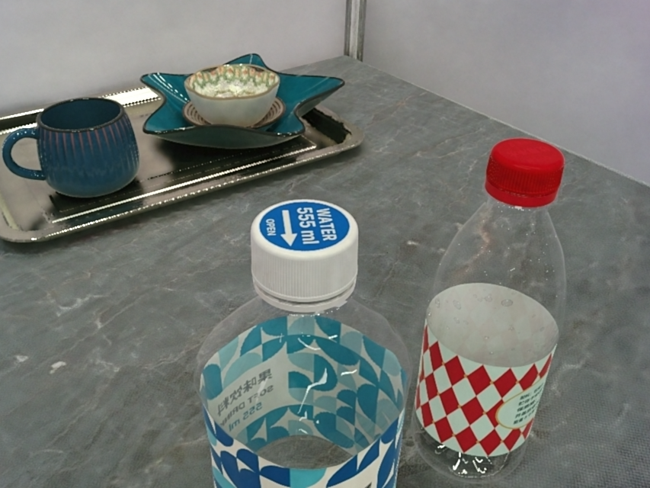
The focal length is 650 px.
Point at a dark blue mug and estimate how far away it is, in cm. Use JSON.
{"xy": [84, 133], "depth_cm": 52.1}
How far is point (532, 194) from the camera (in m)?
0.25
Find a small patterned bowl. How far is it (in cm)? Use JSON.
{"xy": [241, 93], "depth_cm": 67.7}
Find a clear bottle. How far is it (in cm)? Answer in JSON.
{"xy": [502, 274], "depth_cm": 26.1}
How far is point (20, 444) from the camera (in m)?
0.35
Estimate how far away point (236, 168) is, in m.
0.60
